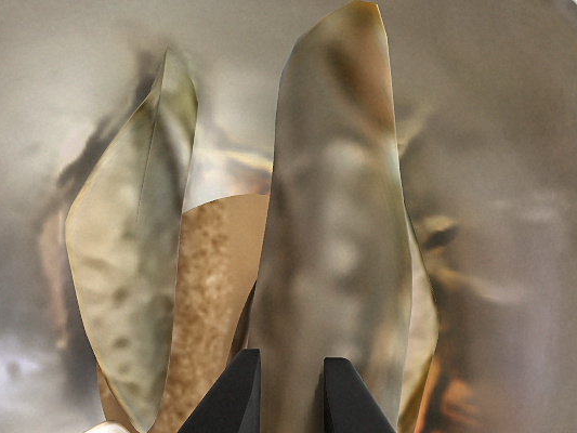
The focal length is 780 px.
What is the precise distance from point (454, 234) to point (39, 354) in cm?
16.2

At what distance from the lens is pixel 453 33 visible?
221 millimetres

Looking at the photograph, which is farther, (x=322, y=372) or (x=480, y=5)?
(x=480, y=5)

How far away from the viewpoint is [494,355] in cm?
25.9

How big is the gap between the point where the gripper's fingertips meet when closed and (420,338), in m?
0.146

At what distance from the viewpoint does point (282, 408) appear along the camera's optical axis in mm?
117

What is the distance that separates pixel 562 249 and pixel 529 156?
30 millimetres

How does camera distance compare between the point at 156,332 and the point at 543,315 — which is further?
the point at 156,332

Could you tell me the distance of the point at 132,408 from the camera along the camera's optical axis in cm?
29.2

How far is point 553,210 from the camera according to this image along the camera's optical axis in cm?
23.0

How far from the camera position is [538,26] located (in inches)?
7.50

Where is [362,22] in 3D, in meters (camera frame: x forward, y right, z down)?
(0.122, 0.011, -0.030)

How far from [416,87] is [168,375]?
5.64 inches

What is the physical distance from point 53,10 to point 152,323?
0.112 meters

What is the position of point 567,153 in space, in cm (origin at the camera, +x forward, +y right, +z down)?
(21.3, 7.7, -1.7)

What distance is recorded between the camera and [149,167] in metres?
0.273

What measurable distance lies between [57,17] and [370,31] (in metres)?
0.164

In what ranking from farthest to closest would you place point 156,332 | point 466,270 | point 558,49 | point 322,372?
point 156,332 → point 466,270 → point 558,49 → point 322,372

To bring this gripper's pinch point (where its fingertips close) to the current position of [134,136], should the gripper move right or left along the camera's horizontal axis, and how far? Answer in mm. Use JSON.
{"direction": "left", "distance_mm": 55}

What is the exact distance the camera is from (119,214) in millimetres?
279

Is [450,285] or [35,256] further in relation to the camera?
[35,256]

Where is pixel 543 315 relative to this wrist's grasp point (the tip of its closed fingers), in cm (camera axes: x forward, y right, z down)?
(11.8, 7.9, 0.5)

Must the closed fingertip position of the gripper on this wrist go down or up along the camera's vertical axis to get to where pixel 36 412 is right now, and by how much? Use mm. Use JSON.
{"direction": "down", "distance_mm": 48}

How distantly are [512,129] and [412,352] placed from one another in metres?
0.083

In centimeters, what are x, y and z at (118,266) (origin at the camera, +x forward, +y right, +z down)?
(28.2, -6.1, 1.8)

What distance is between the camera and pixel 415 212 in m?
0.273

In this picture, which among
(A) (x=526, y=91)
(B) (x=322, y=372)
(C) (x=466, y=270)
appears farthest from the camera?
(C) (x=466, y=270)
